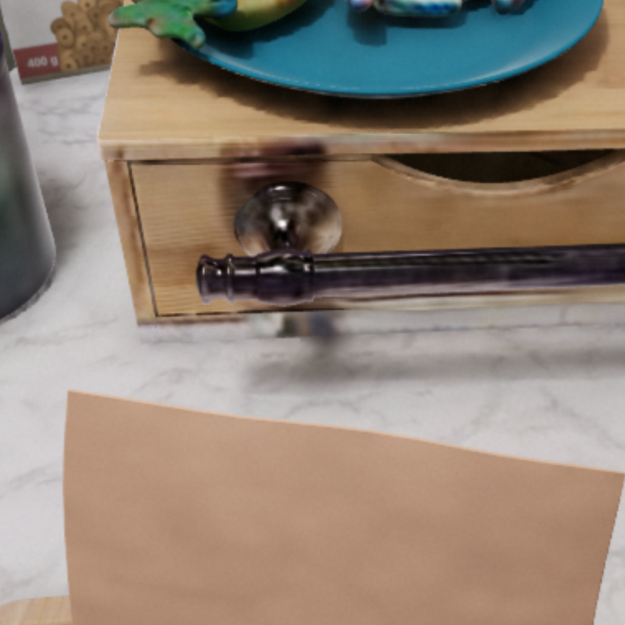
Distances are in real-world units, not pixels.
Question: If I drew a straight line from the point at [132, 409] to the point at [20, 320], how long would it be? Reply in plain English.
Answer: My estimate is 48.3 centimeters.

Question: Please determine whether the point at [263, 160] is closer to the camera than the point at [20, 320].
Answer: Yep

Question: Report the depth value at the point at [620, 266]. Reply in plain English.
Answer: Around 45.9 centimeters.

